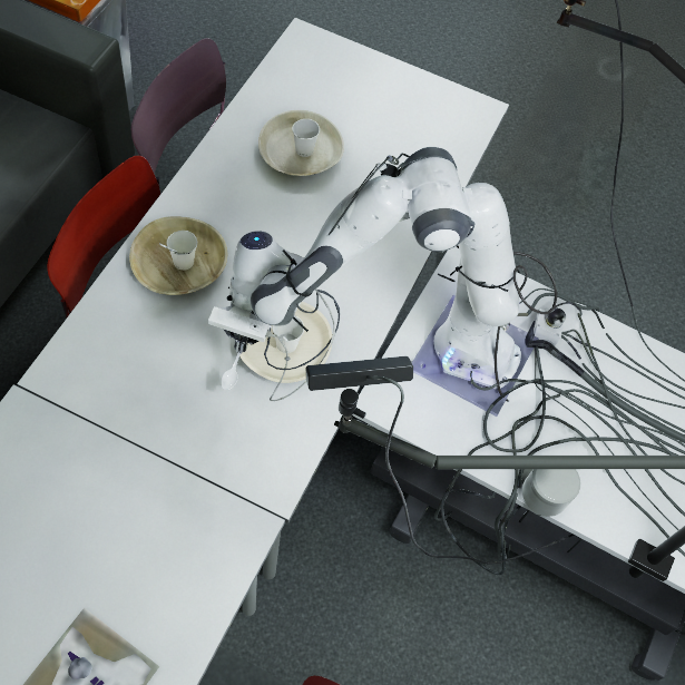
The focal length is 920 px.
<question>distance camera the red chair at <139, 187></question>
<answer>8.7 feet</answer>
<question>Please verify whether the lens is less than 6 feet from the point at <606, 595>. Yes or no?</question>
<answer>no</answer>
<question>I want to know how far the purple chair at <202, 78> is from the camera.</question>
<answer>9.6 feet</answer>
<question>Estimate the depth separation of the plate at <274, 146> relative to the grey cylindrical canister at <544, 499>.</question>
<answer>1.9 feet</answer>
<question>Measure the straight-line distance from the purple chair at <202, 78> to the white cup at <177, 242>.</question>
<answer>2.5 feet</answer>
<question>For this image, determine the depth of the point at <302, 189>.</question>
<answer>8.6 feet</answer>
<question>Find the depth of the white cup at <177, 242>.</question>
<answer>8.0 feet</answer>
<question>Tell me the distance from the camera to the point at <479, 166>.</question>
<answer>12.1 feet</answer>
